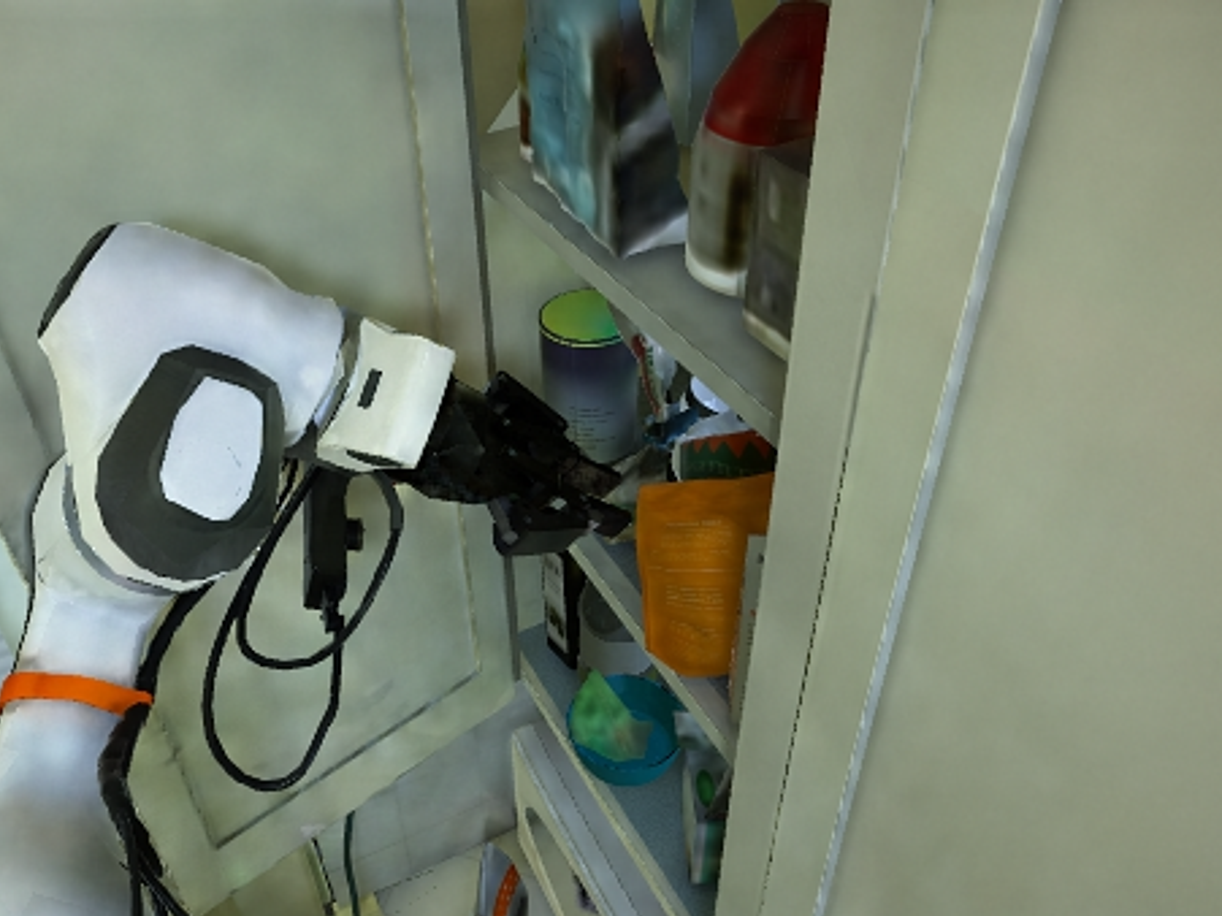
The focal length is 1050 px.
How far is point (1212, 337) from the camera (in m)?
0.297
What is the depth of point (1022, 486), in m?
0.381
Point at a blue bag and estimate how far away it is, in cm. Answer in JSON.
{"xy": [589, 66], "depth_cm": 62.3}
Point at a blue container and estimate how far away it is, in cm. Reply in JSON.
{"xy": [662, 749], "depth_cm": 107.6}
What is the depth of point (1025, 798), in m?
0.435
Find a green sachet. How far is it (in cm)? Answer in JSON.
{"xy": [594, 730], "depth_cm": 105.6}
